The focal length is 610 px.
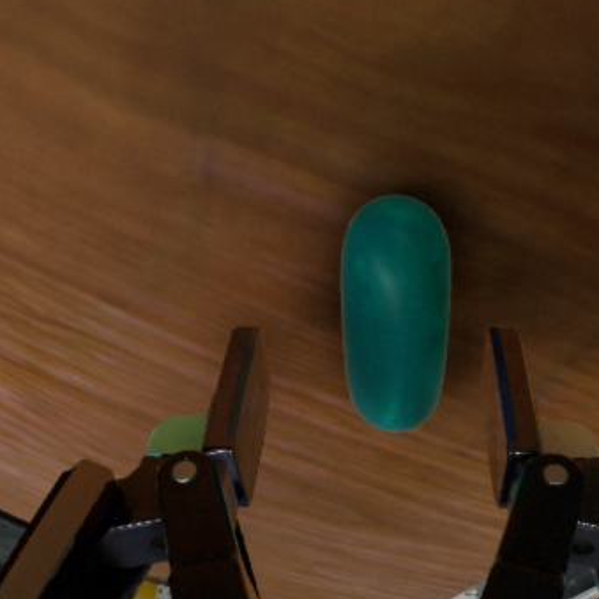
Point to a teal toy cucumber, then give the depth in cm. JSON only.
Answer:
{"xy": [400, 264], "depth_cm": 12.4}

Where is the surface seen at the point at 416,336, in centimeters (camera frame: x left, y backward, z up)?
(-2.6, -13.4, -0.8)

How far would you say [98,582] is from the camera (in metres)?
0.114

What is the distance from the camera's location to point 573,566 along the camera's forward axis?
143.2cm

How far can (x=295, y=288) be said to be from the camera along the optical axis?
0.158m

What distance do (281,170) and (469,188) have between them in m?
0.042

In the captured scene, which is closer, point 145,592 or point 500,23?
point 500,23

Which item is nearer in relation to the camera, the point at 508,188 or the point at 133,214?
the point at 508,188

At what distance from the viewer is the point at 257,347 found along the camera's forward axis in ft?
0.454

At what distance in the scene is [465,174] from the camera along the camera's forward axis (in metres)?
0.129

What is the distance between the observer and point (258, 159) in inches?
5.30

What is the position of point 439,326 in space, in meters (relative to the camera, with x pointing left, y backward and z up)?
(-0.031, -0.135, -0.006)

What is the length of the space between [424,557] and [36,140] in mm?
221

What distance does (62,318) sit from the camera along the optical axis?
0.180 metres

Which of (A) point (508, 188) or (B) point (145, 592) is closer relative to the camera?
(A) point (508, 188)

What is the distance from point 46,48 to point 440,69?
0.087 metres

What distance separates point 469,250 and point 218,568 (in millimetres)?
92

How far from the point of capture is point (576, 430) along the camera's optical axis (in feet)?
0.363
